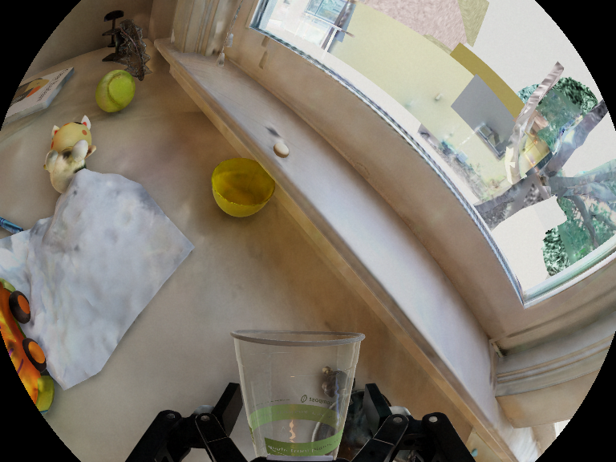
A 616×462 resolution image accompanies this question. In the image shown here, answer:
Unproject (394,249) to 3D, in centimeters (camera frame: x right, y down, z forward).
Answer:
(7.4, 1.6, 18.2)

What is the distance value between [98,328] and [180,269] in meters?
0.092

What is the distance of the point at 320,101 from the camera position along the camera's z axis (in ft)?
0.669

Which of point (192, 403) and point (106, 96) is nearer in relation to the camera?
point (192, 403)

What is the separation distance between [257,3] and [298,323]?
37.6cm

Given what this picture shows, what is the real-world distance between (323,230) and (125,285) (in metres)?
0.169

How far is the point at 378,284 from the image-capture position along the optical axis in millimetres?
159

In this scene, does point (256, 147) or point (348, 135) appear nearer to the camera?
point (256, 147)

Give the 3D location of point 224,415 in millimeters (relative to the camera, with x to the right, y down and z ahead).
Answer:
(-46, 103, 88)

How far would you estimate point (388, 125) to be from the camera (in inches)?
6.81

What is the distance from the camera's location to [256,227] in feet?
0.718

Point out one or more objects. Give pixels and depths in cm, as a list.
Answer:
- yellow cup (245, 176): 22.7 cm
- green tennis ball (122, 88): 17.7 cm
- white mottled sheet (122, 240): 14.3 cm
- yellow animal toy (75, 145): 11.8 cm
- clear cup (295, 395): 9.3 cm

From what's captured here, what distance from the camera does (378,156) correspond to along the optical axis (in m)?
0.195

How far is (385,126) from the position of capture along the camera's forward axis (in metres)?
0.175

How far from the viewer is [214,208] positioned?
209 millimetres

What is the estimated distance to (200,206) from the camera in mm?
203

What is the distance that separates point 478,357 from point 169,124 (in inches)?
18.50
